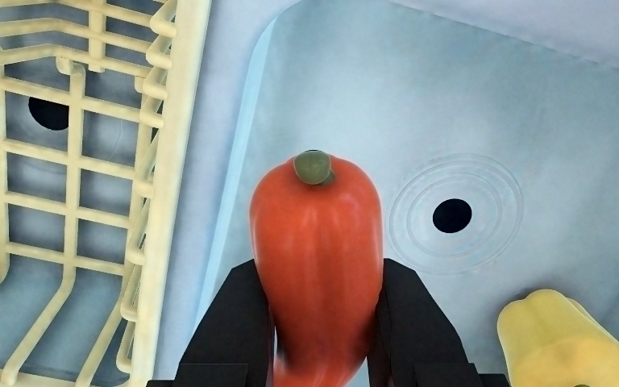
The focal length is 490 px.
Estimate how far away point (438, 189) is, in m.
0.217
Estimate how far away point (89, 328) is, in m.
0.213
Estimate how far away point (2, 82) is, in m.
0.179
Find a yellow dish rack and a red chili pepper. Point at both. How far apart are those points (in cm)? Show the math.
Yellow dish rack: at (170, 131), depth ≈ 13.3 cm
Red chili pepper: at (335, 239), depth ≈ 8.9 cm
Gap across the image ≈ 4.9 cm
Depth gap = 13.3 − 8.9 = 4.4 cm
Straight-line distance = √(gap across the image² + depth gap²) = √(4.9² + 4.4²) = 6.6 cm
